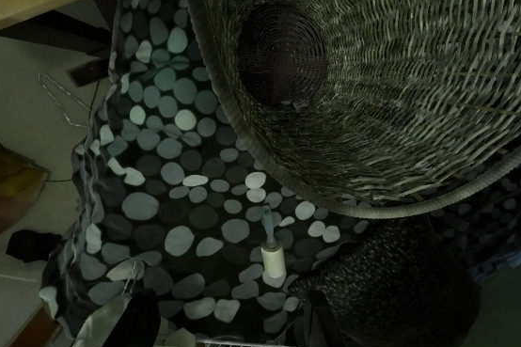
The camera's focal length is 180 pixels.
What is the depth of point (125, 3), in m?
0.363
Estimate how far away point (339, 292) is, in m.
0.524
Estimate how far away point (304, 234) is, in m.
0.533
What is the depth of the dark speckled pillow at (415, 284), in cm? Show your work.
Physical span: about 39.1 cm
Endpoints: (348, 335), (454, 256)
Span in pixels = sqrt((454 - 348)^2 + (335 - 256)^2) = 132 px
Depth = focal length * physical span / span in pixels = 180 * 39.1 / 132 = 53.3 cm
